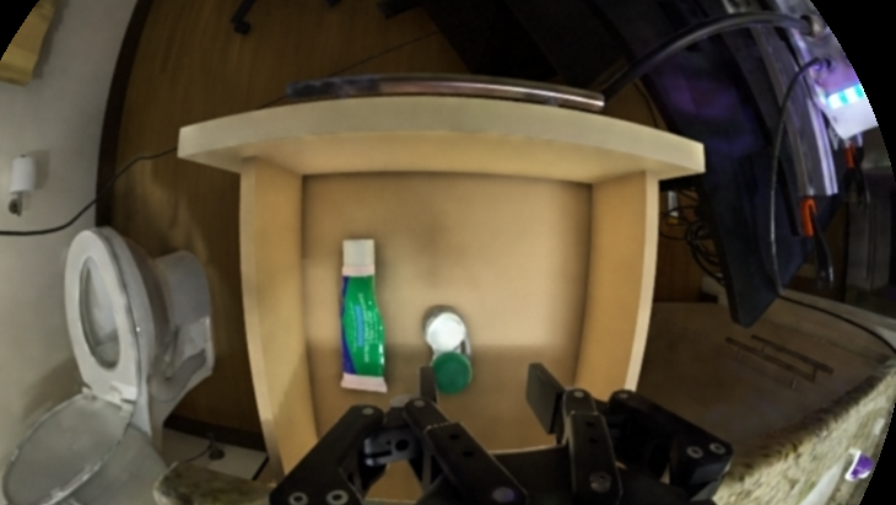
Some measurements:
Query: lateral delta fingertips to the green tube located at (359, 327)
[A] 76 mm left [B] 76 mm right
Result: A
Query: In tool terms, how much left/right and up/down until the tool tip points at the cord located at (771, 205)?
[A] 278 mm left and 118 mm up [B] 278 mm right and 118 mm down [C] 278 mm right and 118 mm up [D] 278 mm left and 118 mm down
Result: C
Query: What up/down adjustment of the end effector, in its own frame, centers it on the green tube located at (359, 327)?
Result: 5 mm up
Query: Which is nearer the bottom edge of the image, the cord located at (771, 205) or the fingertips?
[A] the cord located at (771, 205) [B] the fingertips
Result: B
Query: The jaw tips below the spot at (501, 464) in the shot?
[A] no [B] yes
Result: A
